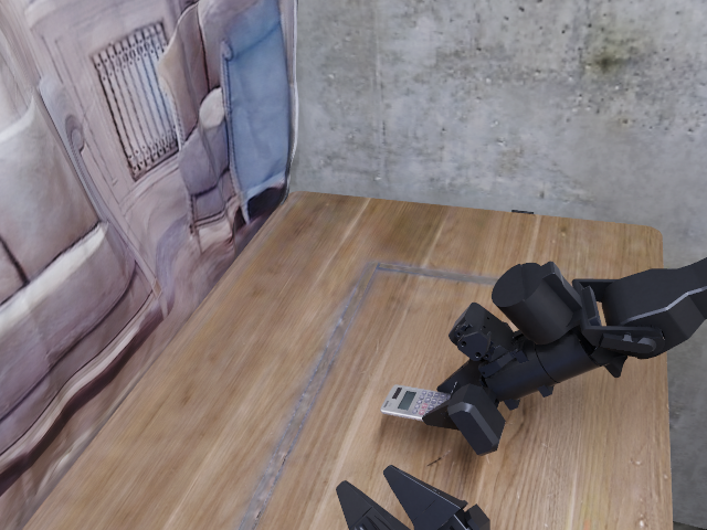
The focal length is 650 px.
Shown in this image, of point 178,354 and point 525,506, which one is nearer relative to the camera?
point 525,506

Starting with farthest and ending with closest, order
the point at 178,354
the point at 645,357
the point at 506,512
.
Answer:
the point at 178,354 → the point at 506,512 → the point at 645,357

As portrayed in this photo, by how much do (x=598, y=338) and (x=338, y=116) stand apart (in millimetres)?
830

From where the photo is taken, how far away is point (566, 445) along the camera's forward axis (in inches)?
32.77

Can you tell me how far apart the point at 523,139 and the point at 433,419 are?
25.84 inches

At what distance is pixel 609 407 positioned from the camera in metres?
0.874

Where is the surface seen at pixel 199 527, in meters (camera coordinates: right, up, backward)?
(-0.185, -0.314, -0.784)

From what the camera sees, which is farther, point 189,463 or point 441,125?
point 441,125

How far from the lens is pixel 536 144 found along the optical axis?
1.193m

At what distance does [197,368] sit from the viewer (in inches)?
39.47

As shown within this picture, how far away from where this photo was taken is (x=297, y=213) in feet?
4.394

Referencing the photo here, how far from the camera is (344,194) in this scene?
55.70 inches

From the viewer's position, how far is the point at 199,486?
0.831 m

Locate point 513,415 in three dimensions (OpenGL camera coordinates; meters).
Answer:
(0.214, -0.202, -0.878)

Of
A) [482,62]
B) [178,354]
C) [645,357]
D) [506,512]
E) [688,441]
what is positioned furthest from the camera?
[688,441]

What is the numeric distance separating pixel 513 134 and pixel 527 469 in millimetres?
633

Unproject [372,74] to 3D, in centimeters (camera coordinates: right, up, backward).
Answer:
(3.6, 35.8, -122.9)

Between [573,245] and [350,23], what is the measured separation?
568mm

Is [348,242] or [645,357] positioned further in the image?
[348,242]

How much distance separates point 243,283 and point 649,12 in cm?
79.1

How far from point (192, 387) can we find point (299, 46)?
0.673 meters

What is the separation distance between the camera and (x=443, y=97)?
1.205 m

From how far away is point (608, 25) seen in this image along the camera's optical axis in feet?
3.403
